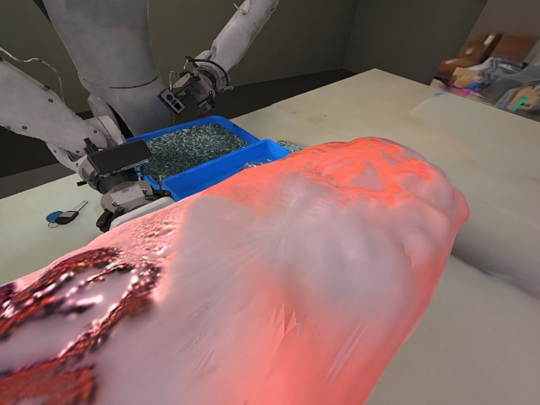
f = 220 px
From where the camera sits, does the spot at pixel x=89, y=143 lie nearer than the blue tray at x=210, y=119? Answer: Yes.
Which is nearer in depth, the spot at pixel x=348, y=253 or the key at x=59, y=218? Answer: spot at pixel x=348, y=253
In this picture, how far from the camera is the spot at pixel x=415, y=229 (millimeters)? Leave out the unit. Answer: 184
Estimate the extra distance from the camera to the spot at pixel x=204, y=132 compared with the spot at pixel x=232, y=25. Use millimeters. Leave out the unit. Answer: 160
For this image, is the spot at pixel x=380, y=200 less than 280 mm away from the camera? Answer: Yes.
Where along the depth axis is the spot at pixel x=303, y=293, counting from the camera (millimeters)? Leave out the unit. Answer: 132
